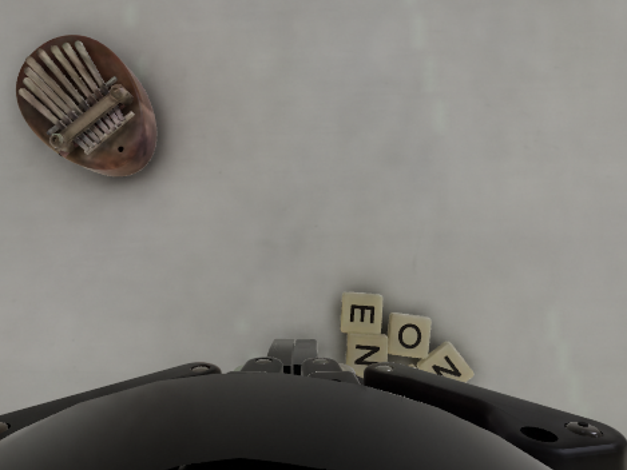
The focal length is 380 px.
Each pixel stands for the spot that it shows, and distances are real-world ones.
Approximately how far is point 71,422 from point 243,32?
0.208 meters

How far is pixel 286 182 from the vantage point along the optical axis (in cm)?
18.7

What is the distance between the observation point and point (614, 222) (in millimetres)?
186

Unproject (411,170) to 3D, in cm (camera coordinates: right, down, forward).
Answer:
(4.8, -3.2, 18.8)

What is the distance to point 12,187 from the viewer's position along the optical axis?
18.7cm

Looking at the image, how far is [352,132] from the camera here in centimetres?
18.9

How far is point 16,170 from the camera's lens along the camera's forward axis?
0.188 m

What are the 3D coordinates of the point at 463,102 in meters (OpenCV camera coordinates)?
(0.075, -0.067, 0.191)

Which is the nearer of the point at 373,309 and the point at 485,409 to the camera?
the point at 485,409

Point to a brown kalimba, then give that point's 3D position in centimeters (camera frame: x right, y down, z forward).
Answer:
[84,72], at (-10.2, -7.3, 16.5)

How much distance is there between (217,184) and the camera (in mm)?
187

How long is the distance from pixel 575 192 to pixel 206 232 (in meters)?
0.182

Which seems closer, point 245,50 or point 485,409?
point 485,409

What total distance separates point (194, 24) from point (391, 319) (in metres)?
0.180

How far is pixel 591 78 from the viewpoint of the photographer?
0.628 ft

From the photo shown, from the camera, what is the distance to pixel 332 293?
18.3 centimetres

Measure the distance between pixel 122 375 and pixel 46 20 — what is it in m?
0.188
